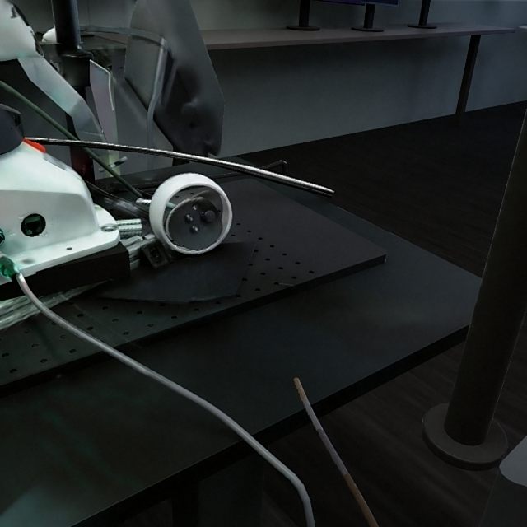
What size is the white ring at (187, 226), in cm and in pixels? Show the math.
True span ~ 9.8 cm
Edge pixels: (160, 184), (219, 243)
Span in the image = sqrt((219 - 160)**2 + (243 - 184)**2) = 83 px
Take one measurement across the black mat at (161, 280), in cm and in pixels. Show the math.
True span ~ 16.9 cm
Edge pixels: (94, 291), (246, 267)
Span in the image = sqrt((246 - 94)**2 + (291 - 267)**2) = 154 px
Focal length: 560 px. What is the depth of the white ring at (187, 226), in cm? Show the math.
Depth = focal length * true span / span in the image = 560 * 9.8 / 83 = 66.1 cm
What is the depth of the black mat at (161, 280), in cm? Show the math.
Depth = focal length * true span / span in the image = 560 * 16.9 / 154 = 61.5 cm
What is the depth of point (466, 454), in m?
0.411
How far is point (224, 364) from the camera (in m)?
0.509
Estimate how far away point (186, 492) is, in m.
0.530
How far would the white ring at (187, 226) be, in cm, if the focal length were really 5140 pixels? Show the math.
Depth = focal length * true span / span in the image = 5140 * 9.8 / 83 = 606.9 cm
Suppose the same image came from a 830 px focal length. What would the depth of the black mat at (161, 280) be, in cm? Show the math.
Depth = focal length * true span / span in the image = 830 * 16.9 / 154 = 91.1 cm
